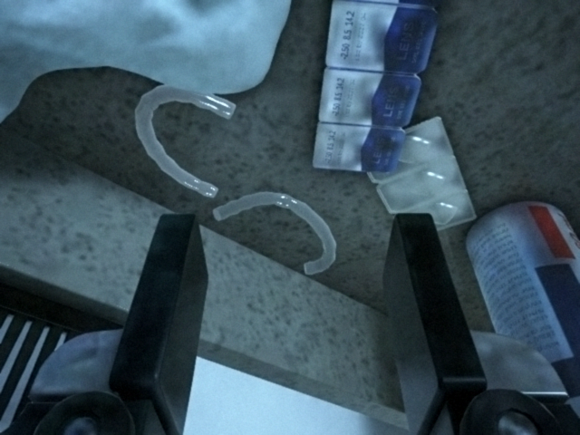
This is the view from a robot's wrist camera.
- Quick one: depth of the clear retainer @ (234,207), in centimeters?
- Depth: 27.8 centimeters.
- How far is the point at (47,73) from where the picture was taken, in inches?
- The camera is 8.8 inches from the point at (47,73).
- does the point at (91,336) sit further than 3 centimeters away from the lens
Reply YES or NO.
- YES
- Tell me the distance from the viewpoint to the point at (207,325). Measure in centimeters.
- Looks like 25.4 centimeters.
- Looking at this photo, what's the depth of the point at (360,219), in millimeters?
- 295 millimeters or so.
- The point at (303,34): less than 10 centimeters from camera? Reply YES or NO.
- NO
